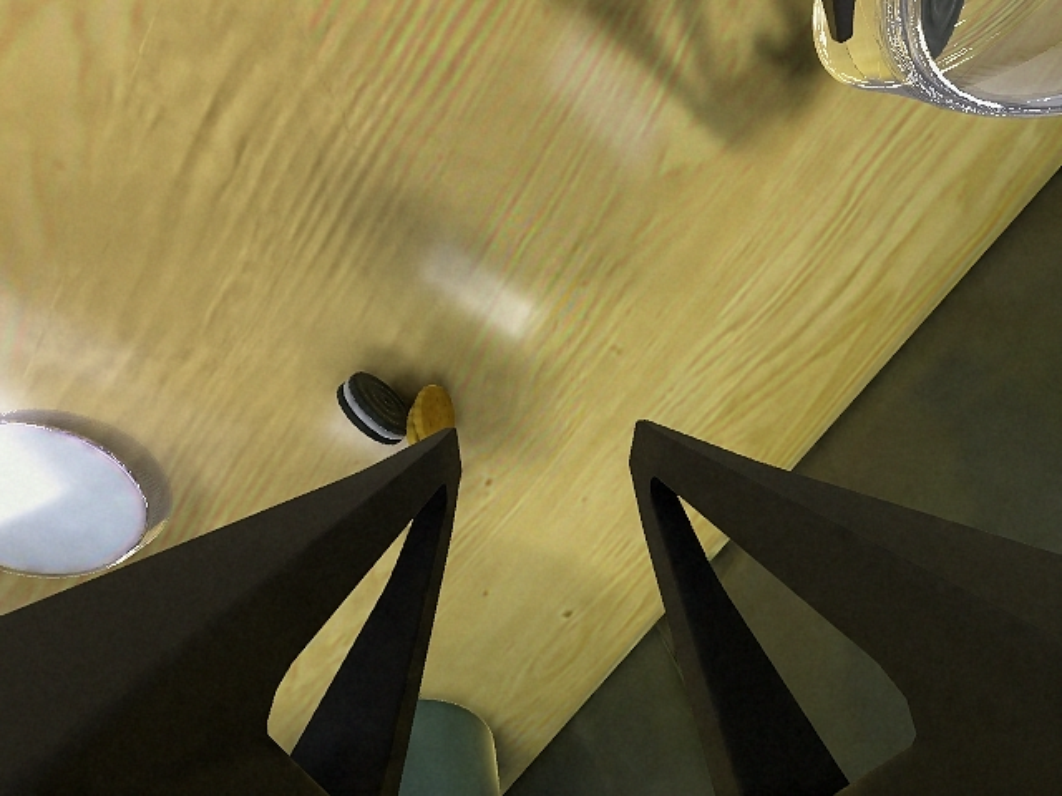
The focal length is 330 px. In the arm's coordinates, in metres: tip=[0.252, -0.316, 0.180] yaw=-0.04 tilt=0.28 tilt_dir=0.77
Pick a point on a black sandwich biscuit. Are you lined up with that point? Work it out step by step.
Black sandwich biscuit: at (384, 417)
Where the gripper would land: (499, 363)
Offset right in the image ≈ -0.057 m
Offset up in the image ≈ -0.016 m
Image right, in the arm's axes = (cos(yaw), sin(yaw)) = (cos(-0.04), sin(-0.04)) = (0.999, -0.040)
Image up, in the arm's axes = (-sin(yaw), cos(yaw)) = (0.040, 0.999)
Move = offset right × image right + offset up × image up = -0.057 × (0.999, -0.040) + (-0.016) × (0.040, 0.999) = (-0.058, -0.014) m
Target = tip + move = (0.252, -0.316) + (-0.058, -0.014) = (0.194, -0.330) m
Distance to move = √((-0.058)² + (-0.014)²) = 0.060 m
Lined up (within 0.02 m)? 0.060 ≥ 0.02, so no
